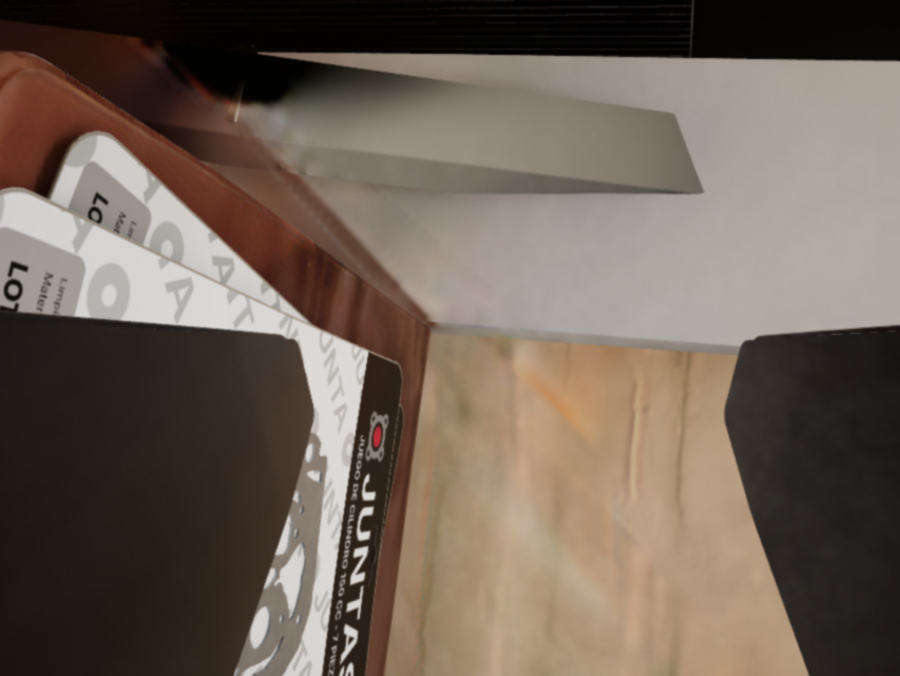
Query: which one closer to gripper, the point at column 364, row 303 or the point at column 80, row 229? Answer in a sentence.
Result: The point at column 80, row 229 is the closer one.
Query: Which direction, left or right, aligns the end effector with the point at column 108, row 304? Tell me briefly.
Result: Left!
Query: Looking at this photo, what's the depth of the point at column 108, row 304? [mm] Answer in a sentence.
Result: It's 230 mm away.
